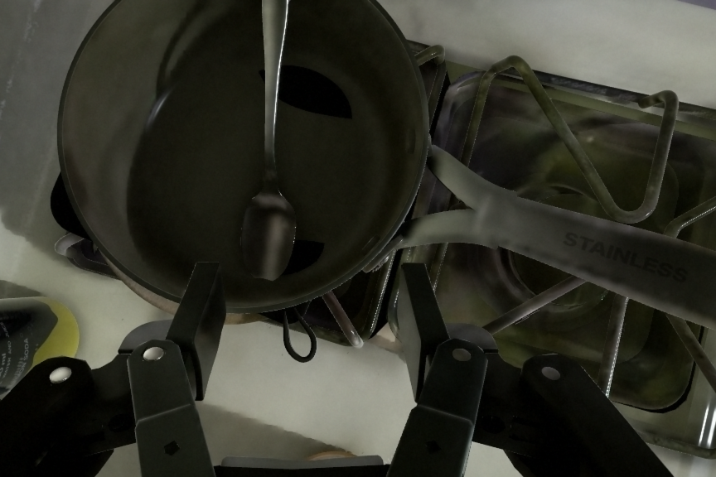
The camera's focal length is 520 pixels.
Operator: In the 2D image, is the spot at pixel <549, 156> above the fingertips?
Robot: Yes
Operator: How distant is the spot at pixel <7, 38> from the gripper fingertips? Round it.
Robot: 31 cm
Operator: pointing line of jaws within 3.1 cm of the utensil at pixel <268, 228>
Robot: No
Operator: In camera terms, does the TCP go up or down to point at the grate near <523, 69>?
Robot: Up
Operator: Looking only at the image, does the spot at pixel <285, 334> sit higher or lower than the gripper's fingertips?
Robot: Lower
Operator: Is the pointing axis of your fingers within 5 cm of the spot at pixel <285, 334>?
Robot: No
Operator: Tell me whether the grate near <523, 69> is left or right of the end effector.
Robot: Right
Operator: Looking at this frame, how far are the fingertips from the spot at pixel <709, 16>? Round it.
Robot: 36 cm
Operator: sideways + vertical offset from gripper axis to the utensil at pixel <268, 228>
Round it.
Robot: Left: 3 cm, then down: 5 cm
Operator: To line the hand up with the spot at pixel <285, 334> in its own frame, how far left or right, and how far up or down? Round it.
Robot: Left: 2 cm, then down: 10 cm
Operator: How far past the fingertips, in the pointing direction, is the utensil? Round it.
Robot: 13 cm
